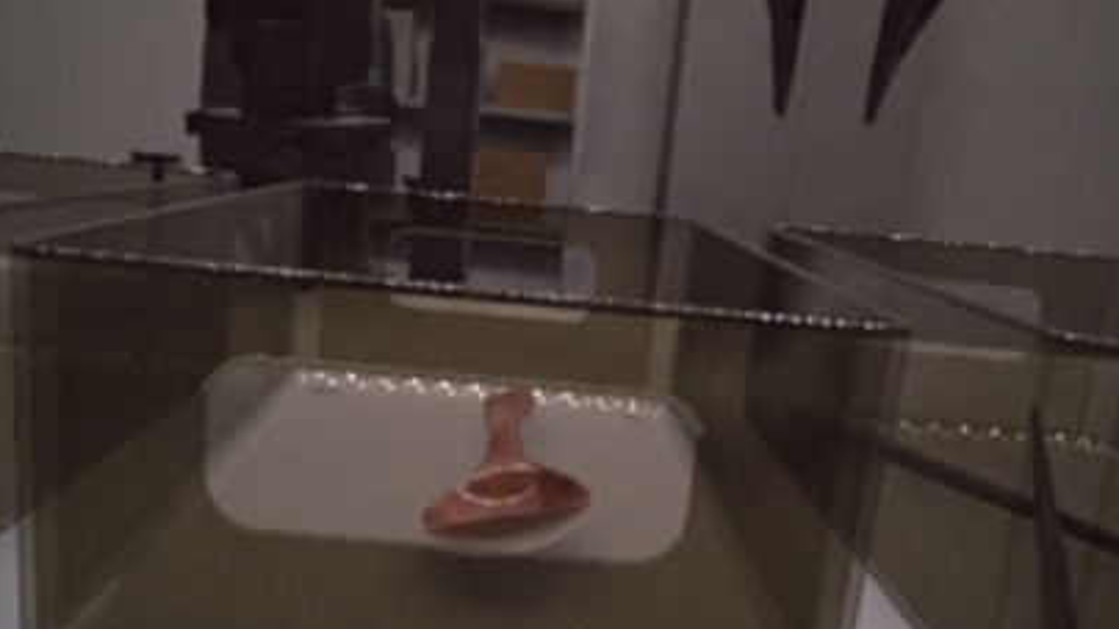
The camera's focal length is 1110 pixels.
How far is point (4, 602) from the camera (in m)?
0.228
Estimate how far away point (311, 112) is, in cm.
61.8
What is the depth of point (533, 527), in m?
0.240
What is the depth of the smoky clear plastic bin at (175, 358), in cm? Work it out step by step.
True size ≈ 14.5 cm
Edges: (14, 415), (883, 488)
Apparent size = sqrt((883 - 14)^2 + (488 - 415)^2) = 872 px
Distance = focal length * true size / apparent size = 1110 * 14.5 / 872 = 18.5 cm
